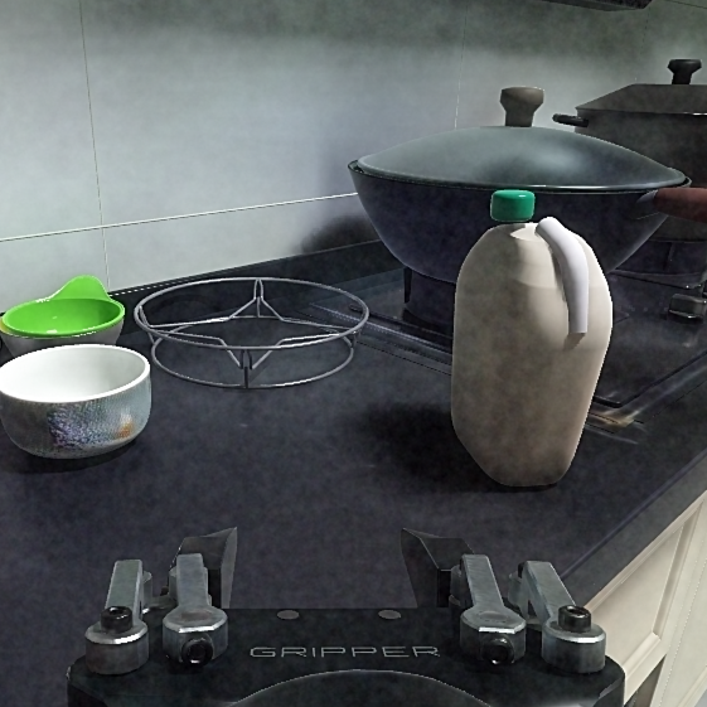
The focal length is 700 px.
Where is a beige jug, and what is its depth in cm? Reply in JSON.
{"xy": [534, 373], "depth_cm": 44.3}
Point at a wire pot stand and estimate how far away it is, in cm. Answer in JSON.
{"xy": [350, 330], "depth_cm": 65.8}
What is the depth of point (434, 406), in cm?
61.7
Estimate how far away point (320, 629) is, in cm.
13.2
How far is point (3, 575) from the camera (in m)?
0.399
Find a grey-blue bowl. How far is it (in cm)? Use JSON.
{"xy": [58, 388], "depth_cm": 57.7}
